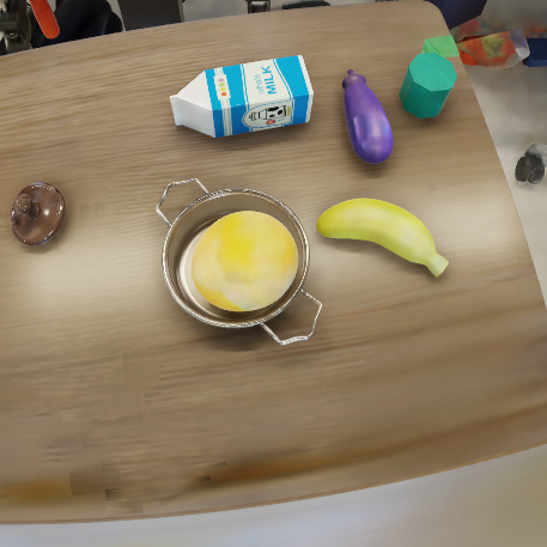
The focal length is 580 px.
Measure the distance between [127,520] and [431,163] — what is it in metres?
0.342

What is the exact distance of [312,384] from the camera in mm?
390

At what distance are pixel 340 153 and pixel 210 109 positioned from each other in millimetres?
108

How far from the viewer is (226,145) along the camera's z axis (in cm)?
44.6

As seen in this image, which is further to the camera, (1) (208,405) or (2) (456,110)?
(2) (456,110)

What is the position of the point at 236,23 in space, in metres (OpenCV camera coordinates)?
(-0.033, -0.222, 0.486)

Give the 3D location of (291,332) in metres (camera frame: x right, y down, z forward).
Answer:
(0.012, 0.041, 0.401)

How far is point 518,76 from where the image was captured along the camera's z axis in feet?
4.293

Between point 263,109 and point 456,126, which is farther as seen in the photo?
point 456,126

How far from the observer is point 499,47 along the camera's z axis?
1208mm

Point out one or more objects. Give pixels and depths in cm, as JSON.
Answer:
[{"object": "yellow banana", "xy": [409, 245], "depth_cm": 39.7}, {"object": "yellow fruit", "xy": [234, 255], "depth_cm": 35.0}, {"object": "shiny brown knobbed disc", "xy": [44, 220], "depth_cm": 40.7}, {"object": "purple eggplant", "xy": [372, 139], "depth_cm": 41.5}]

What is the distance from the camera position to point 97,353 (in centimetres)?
39.3

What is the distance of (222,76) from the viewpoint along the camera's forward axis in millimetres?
417

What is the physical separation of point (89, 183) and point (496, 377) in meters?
0.337

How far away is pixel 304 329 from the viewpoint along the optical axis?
1.319 ft

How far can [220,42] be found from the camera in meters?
0.478

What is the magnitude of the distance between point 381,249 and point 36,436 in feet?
0.920

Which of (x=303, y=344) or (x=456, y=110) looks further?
(x=456, y=110)
